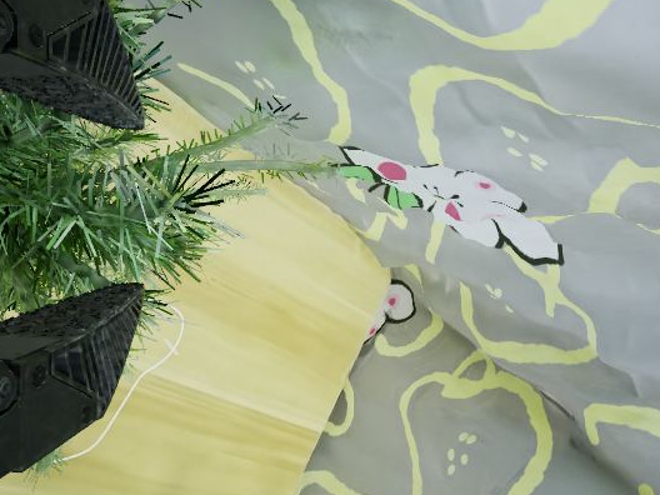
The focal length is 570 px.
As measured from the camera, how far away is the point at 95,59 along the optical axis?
14.8cm

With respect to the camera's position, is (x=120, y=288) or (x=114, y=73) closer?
(x=114, y=73)

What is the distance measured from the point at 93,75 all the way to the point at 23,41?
3.0 cm

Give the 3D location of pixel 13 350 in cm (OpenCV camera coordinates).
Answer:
(-7.2, 2.3, 12.7)

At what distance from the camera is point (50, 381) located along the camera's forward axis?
131 mm

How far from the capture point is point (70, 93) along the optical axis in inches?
6.03

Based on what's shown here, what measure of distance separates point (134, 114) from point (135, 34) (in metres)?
0.056

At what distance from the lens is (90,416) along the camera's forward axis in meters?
0.148

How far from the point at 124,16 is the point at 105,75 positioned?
41 millimetres

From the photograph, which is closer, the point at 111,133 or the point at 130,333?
the point at 130,333

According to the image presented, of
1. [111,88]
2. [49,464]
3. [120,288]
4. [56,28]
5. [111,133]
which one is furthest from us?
[111,133]

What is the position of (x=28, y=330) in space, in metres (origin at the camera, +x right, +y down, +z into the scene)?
(-0.079, 0.021, 0.147)

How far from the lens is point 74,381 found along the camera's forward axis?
0.140 metres

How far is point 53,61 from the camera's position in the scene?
127 mm

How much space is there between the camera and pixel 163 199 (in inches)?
6.79

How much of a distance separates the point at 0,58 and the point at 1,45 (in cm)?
1.1

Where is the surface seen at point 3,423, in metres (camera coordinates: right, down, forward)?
(-0.066, 0.035, 0.115)

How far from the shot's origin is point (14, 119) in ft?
0.662

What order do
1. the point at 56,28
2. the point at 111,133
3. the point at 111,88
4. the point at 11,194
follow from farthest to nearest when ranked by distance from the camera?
the point at 111,133, the point at 11,194, the point at 111,88, the point at 56,28

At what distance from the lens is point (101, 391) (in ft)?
0.511

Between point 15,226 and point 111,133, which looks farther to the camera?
point 111,133
